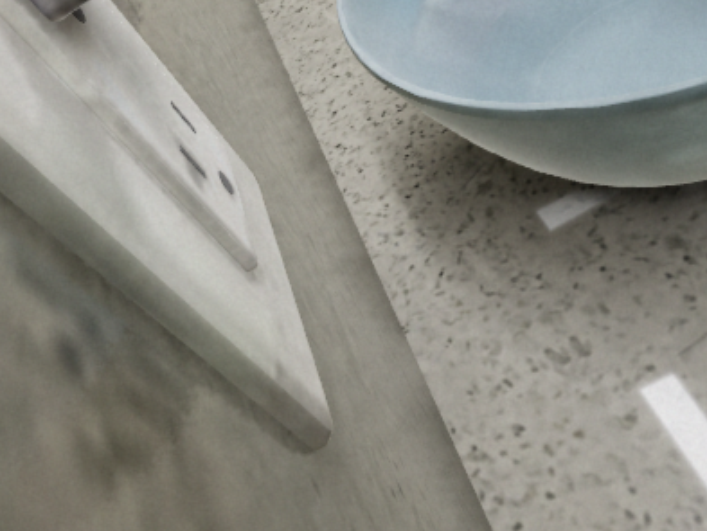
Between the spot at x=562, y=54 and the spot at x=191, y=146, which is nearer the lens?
spot at x=191, y=146

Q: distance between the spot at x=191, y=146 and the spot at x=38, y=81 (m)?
0.038

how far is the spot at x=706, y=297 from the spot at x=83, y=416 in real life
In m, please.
0.244

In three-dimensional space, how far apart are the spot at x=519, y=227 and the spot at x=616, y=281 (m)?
0.047

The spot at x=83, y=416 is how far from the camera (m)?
0.063

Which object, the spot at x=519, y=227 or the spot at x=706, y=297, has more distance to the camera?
spot at x=519, y=227

